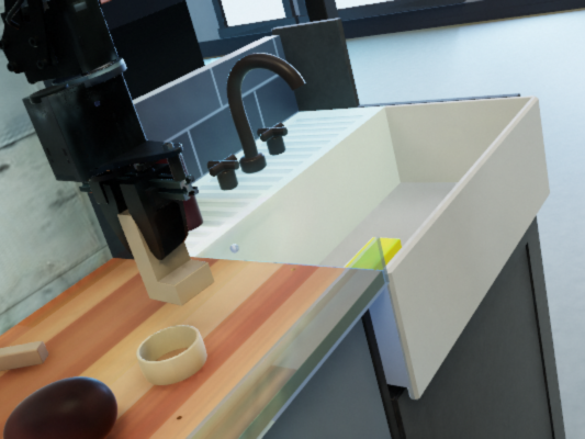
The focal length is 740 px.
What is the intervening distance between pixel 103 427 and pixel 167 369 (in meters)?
0.06

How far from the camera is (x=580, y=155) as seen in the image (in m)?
1.90

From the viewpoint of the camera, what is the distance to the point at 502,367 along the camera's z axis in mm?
716

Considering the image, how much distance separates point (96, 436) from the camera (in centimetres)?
36.7

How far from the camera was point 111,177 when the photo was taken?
404mm

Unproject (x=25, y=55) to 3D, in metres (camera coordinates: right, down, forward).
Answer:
(-0.136, -0.084, 0.380)

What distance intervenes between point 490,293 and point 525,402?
0.17 metres

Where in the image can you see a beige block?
(195, 274)

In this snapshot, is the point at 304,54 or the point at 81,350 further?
the point at 304,54

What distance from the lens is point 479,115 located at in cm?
76.0

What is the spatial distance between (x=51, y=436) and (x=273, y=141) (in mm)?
440

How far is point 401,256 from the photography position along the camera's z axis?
49.3 cm

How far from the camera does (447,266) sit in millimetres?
551

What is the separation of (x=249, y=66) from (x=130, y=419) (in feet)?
1.20

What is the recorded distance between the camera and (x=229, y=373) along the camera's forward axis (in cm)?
41.5

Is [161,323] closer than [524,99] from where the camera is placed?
Yes

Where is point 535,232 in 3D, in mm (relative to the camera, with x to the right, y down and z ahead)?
(256, 13, 779)
